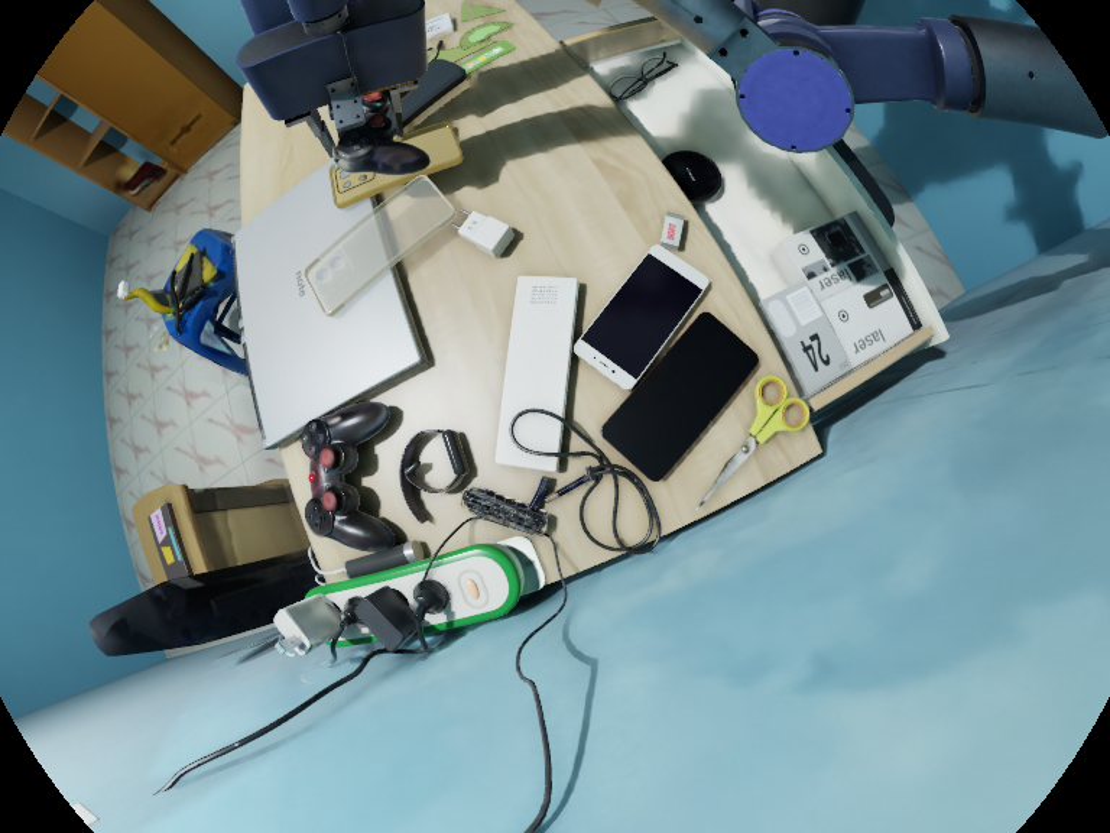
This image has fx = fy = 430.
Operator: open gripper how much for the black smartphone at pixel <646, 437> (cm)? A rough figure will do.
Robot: 8 cm.
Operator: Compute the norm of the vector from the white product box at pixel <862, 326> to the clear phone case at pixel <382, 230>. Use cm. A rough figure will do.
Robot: 57 cm.
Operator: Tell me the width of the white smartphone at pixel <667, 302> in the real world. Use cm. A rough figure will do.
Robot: 7 cm.
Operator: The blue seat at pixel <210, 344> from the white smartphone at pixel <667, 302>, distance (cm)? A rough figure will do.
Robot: 127 cm.
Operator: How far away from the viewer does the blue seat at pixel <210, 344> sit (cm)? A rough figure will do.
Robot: 97 cm.
